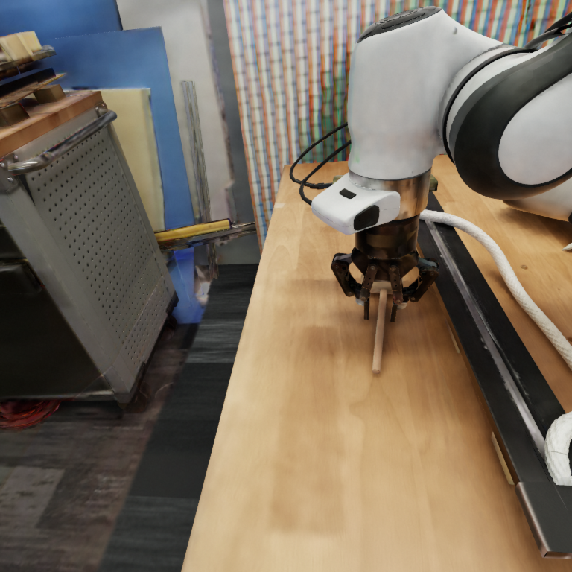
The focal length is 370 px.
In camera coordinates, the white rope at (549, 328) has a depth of 485 mm.
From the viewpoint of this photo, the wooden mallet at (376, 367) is 468 mm away.
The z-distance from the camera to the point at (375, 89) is 328 mm.
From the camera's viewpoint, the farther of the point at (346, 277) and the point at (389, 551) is the point at (346, 277).
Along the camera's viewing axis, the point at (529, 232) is 684 mm out.
